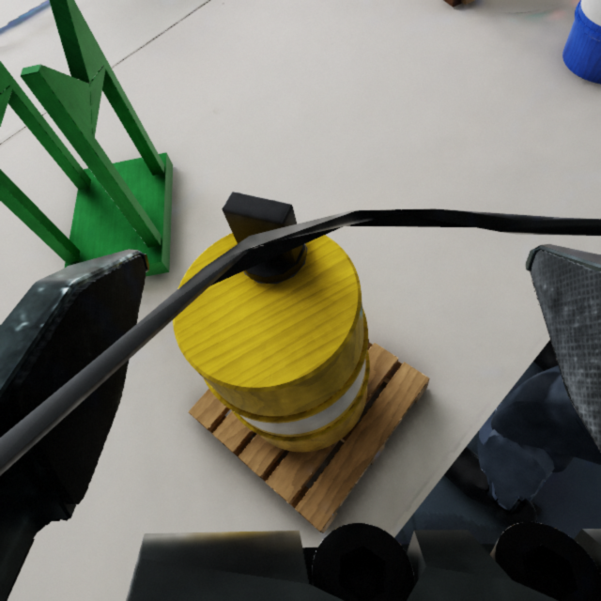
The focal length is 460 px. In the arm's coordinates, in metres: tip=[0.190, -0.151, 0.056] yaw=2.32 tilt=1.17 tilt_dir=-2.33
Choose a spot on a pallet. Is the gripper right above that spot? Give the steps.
Pallet: at (356, 463)
Going straight down, the gripper lands at: (345, 327)
Offset right in the image ~ -0.002 m
Offset up in the image ~ -0.023 m
Image right, in the arm's axes = (cos(yaw), sin(yaw)) = (cos(2.32), sin(2.32)) = (-0.681, 0.732)
Image up, in the arm's axes = (-sin(yaw), cos(yaw)) = (-0.732, -0.681)
Move = offset right * image right + offset up * image up = -0.002 * (-0.681, 0.732) + (-0.023) * (-0.732, -0.681) = (0.018, 0.014) m
Target = tip + move = (0.190, -0.151) + (0.018, 0.014) = (0.208, -0.137) m
Distance to move = sqrt(0.018**2 + 0.014**2) = 0.023 m
Lined up (within 0.02 m)? 0.023 >= 0.02, so no
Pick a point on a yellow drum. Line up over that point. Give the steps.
Yellow drum: at (263, 339)
Going straight down, the gripper lands at: (345, 327)
Offset right in the image ~ -0.024 m
Offset up in the image ~ -0.002 m
Image right, in the arm's axes = (cos(yaw), sin(yaw)) = (cos(2.32), sin(2.32)) = (-0.681, 0.732)
Image up, in the arm's axes = (-sin(yaw), cos(yaw)) = (-0.732, -0.681)
Move = offset right * image right + offset up * image up = -0.024 * (-0.681, 0.732) + (-0.002) * (-0.732, -0.681) = (0.018, -0.016) m
Target = tip + move = (0.190, -0.151) + (0.018, -0.016) = (0.208, -0.167) m
Distance to move = sqrt(0.018**2 + (-0.016)**2) = 0.024 m
Already lined up (within 0.02 m)? 0.024 >= 0.02, so no
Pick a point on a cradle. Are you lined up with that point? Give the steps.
Cradle: at (119, 212)
Going straight down, the gripper lands at: (345, 327)
Offset right in the image ~ -0.143 m
Offset up in the image ~ 0.134 m
Image right, in the arm's axes = (cos(yaw), sin(yaw)) = (cos(2.32), sin(2.32)) = (-0.681, 0.732)
Image up, in the arm's axes = (-sin(yaw), cos(yaw)) = (-0.732, -0.681)
Move = offset right * image right + offset up * image up = -0.143 * (-0.681, 0.732) + 0.134 * (-0.732, -0.681) = (-0.001, -0.196) m
Target = tip + move = (0.190, -0.151) + (-0.001, -0.196) = (0.189, -0.347) m
Distance to move = sqrt((-0.001)**2 + (-0.196)**2) = 0.196 m
Lined up (within 0.02 m)? 0.196 >= 0.02, so no
